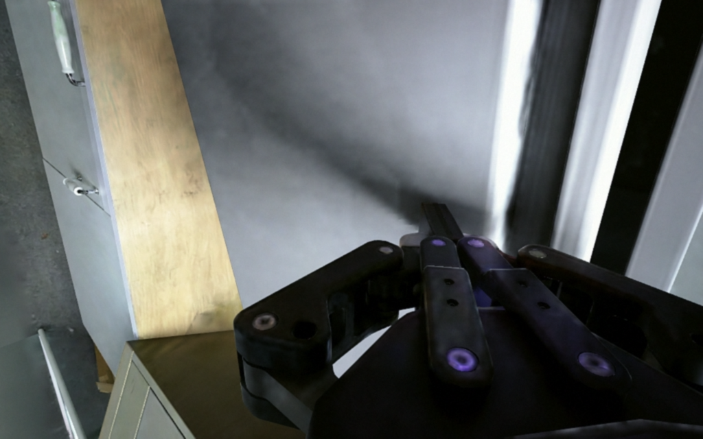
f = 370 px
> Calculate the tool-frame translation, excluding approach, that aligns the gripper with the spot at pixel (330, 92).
Go 48mm left and 53mm up.
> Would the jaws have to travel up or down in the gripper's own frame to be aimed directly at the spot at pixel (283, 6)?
It's up.
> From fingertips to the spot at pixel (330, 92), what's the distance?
About 84mm straight-line.
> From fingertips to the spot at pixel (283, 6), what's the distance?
About 133mm straight-line.
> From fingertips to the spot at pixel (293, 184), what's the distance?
About 109mm straight-line.
